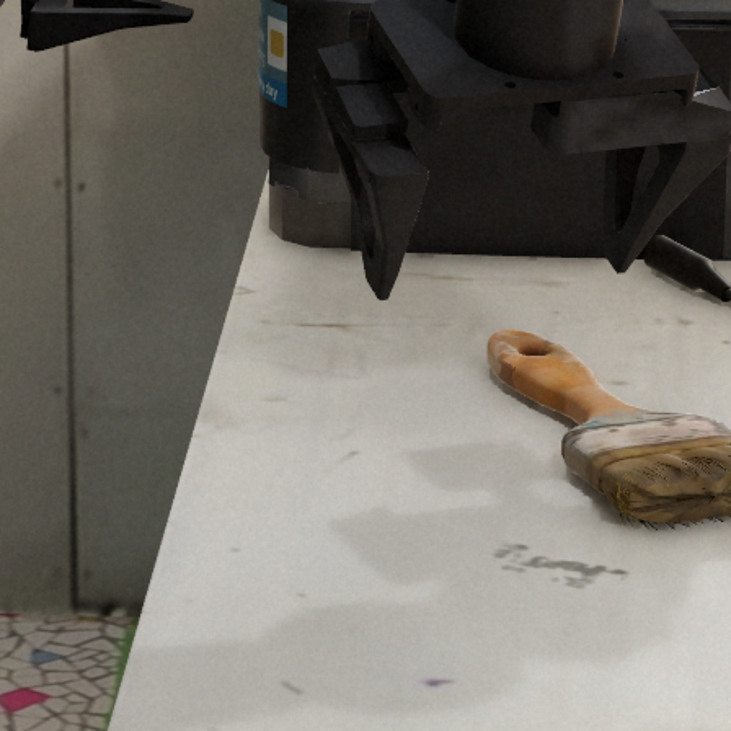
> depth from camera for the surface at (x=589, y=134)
1.54 m
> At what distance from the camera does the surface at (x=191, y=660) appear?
1.47 m
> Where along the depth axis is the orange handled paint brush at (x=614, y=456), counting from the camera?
1.61 m
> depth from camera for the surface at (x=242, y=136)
3.24 m
